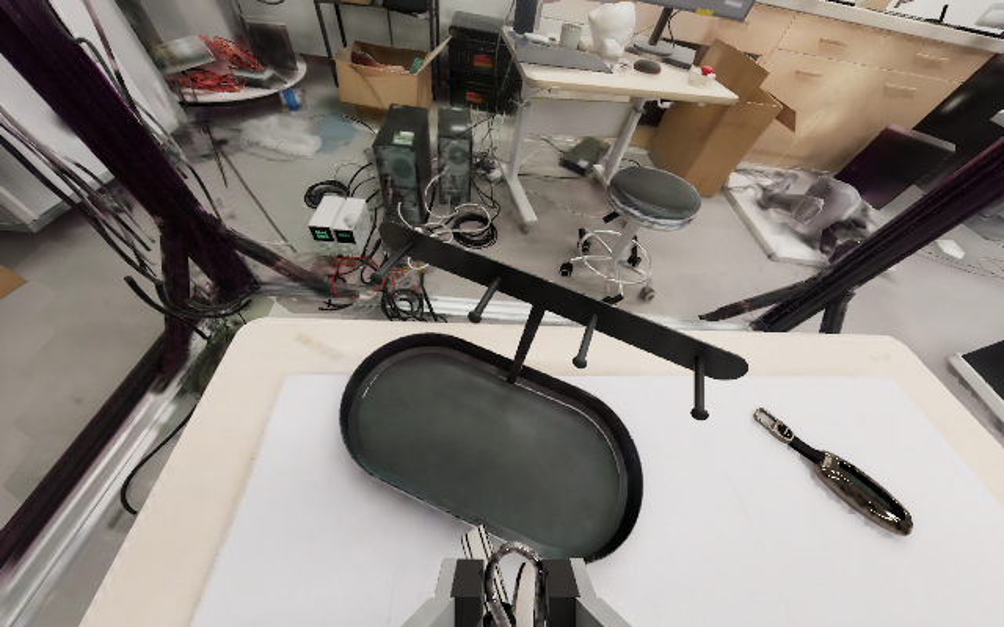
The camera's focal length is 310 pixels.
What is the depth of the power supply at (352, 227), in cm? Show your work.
Real size ≈ 24.1 cm
Endpoints: (342, 254), (364, 199)
Size in pixels = √((364 − 342)² + (254 − 199)²) = 59 px
Distance = focal length × real size / size in pixels = 310 × 24.1 / 59 = 126.6 cm
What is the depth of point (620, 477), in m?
0.310
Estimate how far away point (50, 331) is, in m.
0.946
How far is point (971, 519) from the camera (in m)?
0.335
